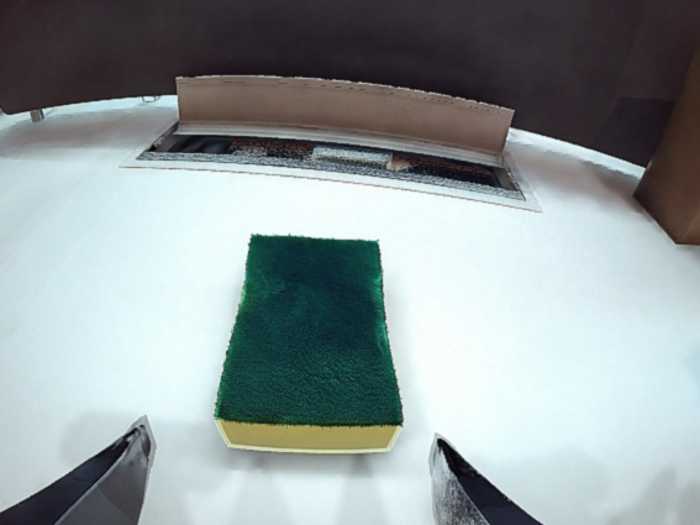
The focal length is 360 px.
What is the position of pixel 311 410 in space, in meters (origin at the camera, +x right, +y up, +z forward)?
(-0.014, -0.053, 0.122)

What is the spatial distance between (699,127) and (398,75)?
13.41 inches

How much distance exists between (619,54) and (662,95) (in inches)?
3.63

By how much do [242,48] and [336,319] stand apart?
34.4 centimetres

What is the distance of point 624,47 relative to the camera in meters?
0.28

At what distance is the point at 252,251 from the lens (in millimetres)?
178

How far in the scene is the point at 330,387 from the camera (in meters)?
0.13

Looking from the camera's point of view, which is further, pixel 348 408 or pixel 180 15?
pixel 180 15

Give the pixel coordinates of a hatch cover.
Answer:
(484, 143)

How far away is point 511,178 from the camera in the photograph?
32.9 centimetres

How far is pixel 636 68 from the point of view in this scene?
295mm

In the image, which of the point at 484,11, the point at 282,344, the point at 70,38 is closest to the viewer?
the point at 282,344

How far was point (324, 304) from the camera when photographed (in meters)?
0.16

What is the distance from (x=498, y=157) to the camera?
36.9 cm

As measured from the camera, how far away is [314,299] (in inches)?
6.35

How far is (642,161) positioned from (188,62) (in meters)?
0.60

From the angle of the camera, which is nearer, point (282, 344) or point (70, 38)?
point (282, 344)

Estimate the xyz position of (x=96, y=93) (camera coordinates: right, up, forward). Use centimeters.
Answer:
(-34.7, 23.1, 37.7)
